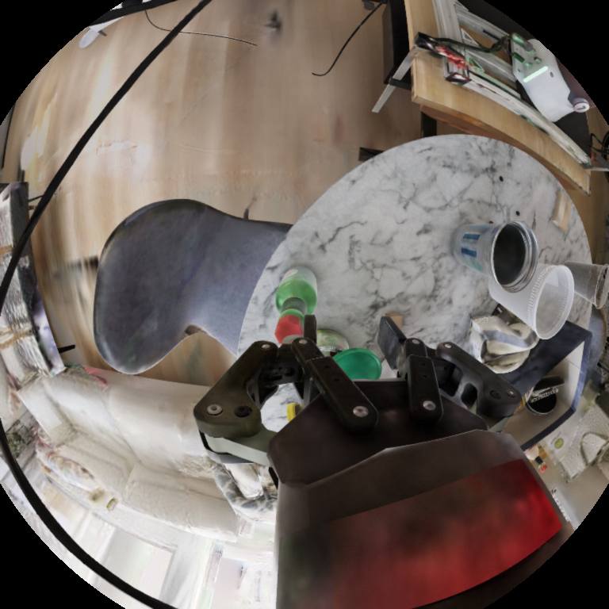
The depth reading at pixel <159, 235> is 39 centimeters.
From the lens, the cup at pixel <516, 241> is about 25 centimeters away.
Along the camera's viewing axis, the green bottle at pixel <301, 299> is 25 centimeters out.
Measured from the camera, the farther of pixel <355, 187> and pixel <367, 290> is pixel <367, 290>.
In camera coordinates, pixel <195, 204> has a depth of 44 centimeters.
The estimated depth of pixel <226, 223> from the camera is 58 centimeters.
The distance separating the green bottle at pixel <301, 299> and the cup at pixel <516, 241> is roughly 32 centimeters.
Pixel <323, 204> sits 33 centimeters from the camera.
